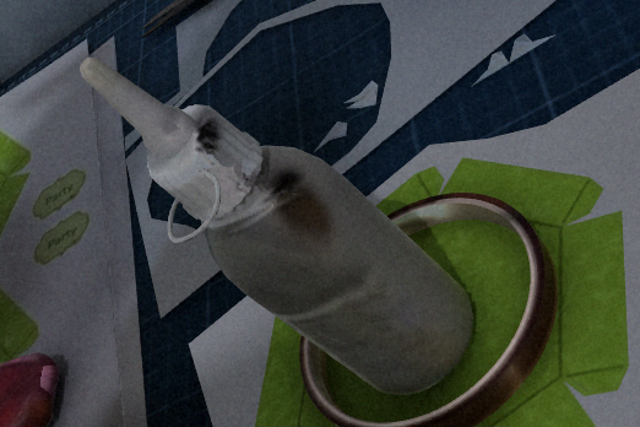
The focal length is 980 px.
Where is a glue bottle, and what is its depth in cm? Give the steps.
Location: (330, 274)
Edges: (300, 334), (387, 216)
Size in the image = √((387 − 300)² + (334 − 216)²) = 147 px
Real size ≈ 4.1 cm
Distance = focal length × real size / size in the image = 980 × 4.1 / 147 = 27.3 cm
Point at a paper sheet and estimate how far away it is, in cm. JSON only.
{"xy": [130, 353], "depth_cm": 40.3}
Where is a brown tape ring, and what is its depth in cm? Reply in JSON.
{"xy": [450, 415], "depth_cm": 27.5}
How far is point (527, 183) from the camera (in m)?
0.32
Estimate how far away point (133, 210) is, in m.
0.47
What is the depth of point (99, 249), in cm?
45.9
